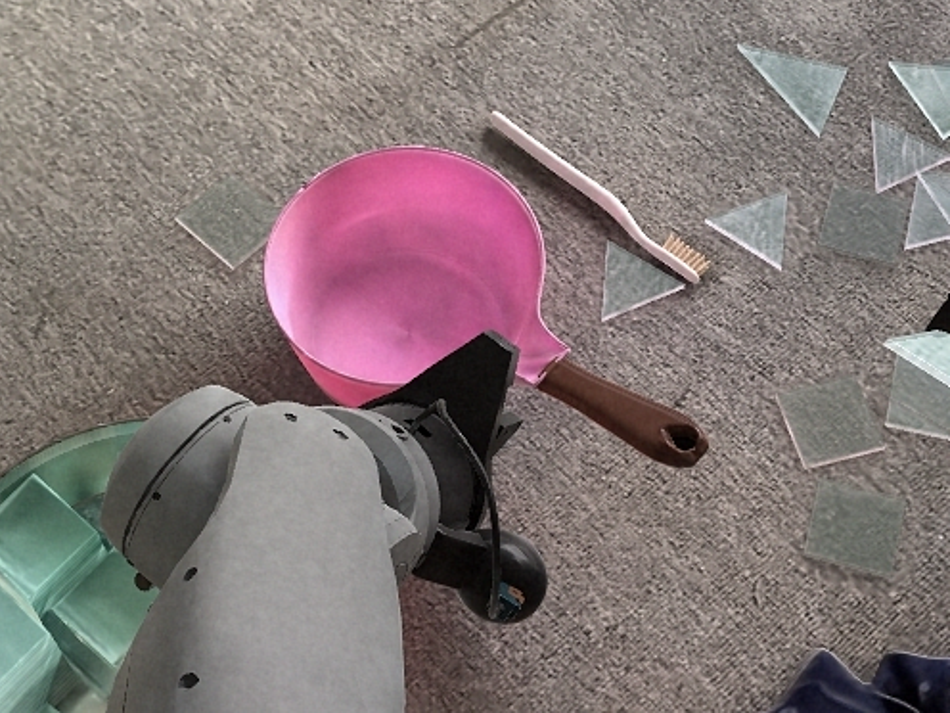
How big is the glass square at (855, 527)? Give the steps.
True span ≈ 5.0 cm
Edge pixels: (812, 516), (897, 538)
Apparent span = √((897 - 812)² + (538 - 516)²) = 88 px
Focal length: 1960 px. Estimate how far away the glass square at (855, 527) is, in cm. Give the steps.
Depth = focal length × true span / apparent span = 1960 × 5.0 / 88 = 111.4 cm
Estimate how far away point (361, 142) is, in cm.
130.1
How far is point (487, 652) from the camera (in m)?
1.12
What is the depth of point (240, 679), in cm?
58.1
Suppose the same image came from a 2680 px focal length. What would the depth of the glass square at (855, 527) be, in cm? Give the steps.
Depth = focal length × true span / apparent span = 2680 × 5.0 / 88 = 152.3 cm
